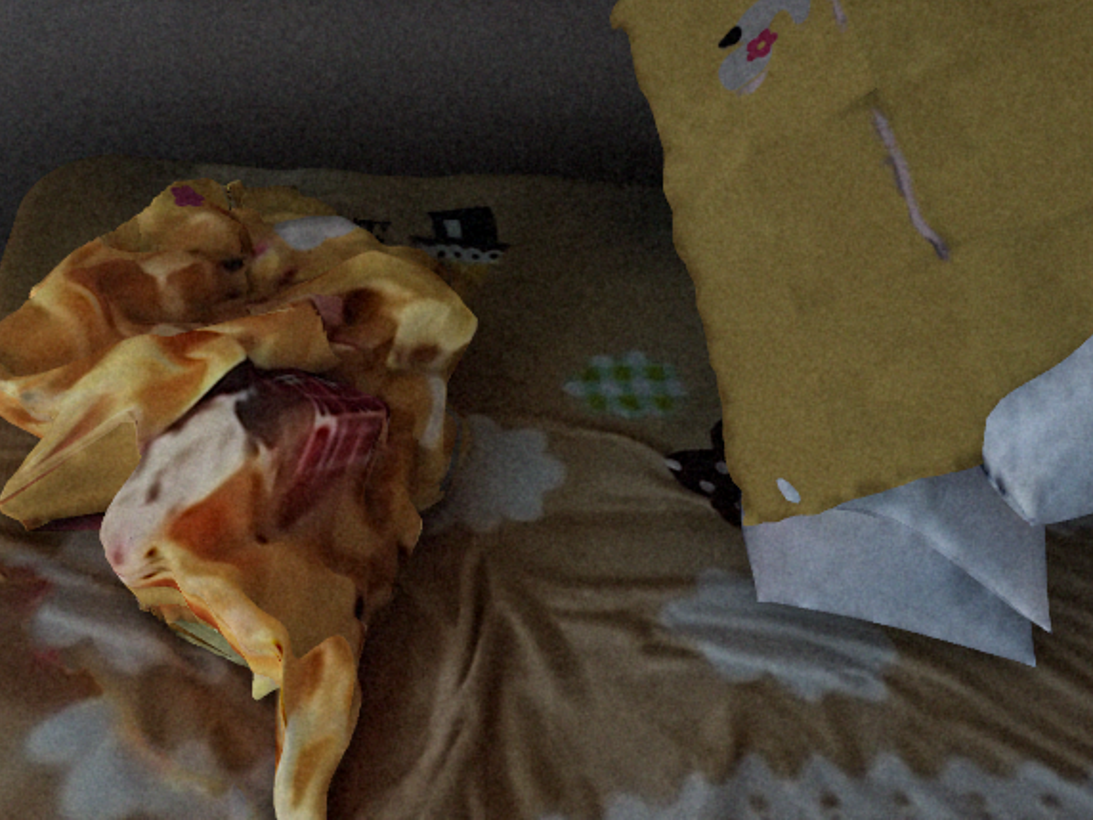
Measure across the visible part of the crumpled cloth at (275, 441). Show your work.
Physical size ≈ 35.3 cm
Opposite edges: (57, 394), (437, 477)
Size in the image = √((437 - 57)² + (477 - 394)²) = 389 px
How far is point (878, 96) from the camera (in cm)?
101.9
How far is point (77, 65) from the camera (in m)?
2.02
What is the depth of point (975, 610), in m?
1.05
